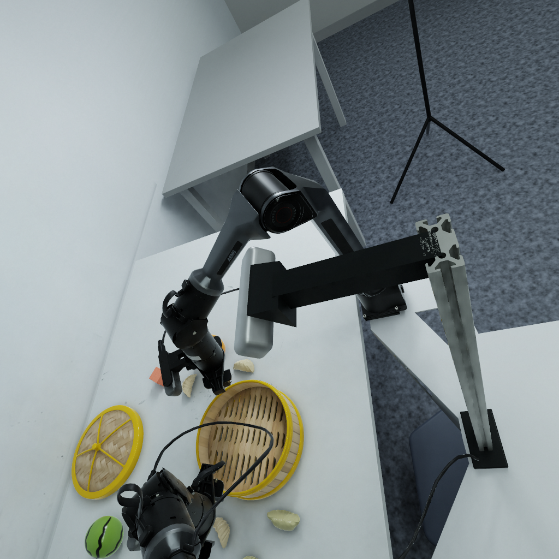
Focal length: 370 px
The segment joining the bamboo steamer located at (287, 458) and the woven steamer lid located at (108, 462) has a length of 48.1 centimetres.
Seen from the camera, the woven steamer lid located at (108, 462) lies at a depth of 89.5 centimetres.
Seen from the camera, the light green dumpling located at (289, 519) lies at a depth of 66.1 centimetres.
The Euclidean distance from the green striped watermelon located at (105, 530) to the beige dumpling located at (224, 529) measures 26.3 centimetres.
The camera is separated from the bamboo steamer located at (287, 458) by 69.1 centimetres.
Of the pair the beige dumpling located at (224, 529) and the spot at (62, 237), the one farther out is the spot at (62, 237).
The distance between the lens and the green striped watermelon located at (105, 530) is 76.3 centimetres.
Out of the spot at (326, 403) and the spot at (28, 249), closest to the camera is the spot at (326, 403).
